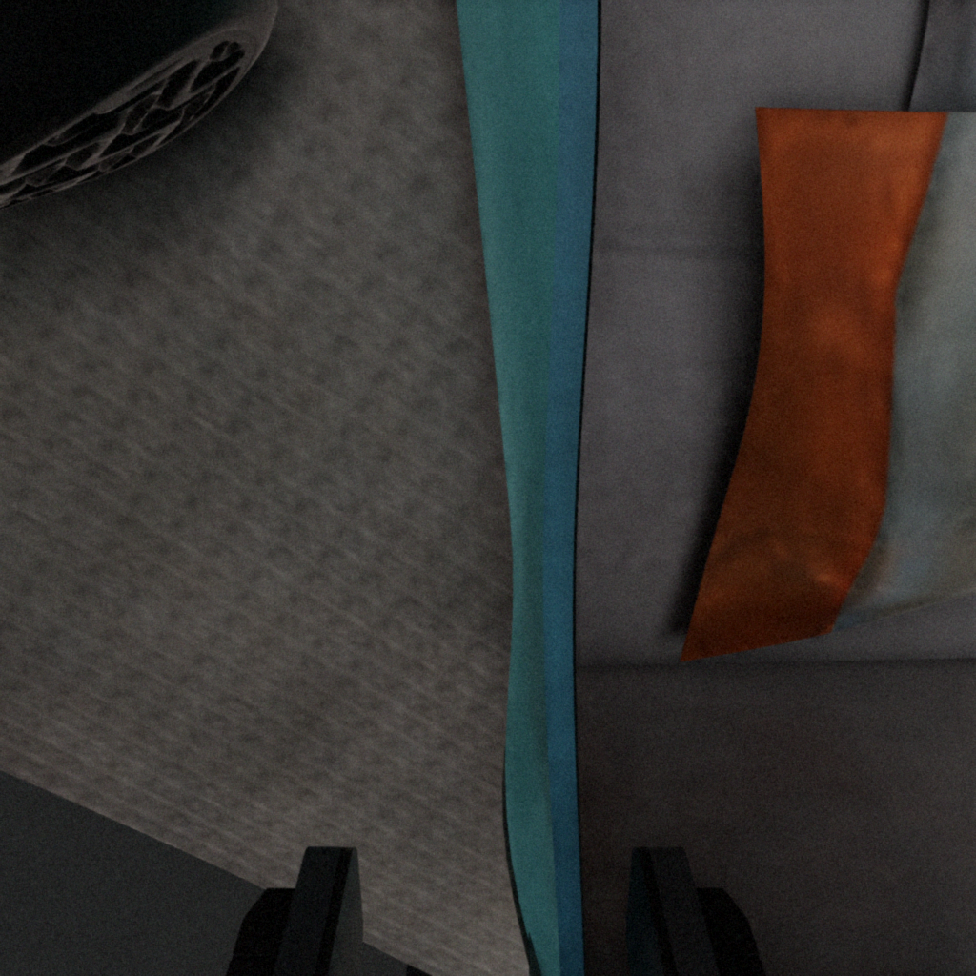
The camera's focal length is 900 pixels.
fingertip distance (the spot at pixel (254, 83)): 15.5 cm.
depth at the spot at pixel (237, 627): 22.9 cm.
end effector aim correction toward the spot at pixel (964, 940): 8.1 cm right, 2.6 cm down.
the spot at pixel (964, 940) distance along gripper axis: 1.8 cm.
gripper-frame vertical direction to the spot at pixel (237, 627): Down.
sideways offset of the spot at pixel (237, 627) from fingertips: 6.4 cm left.
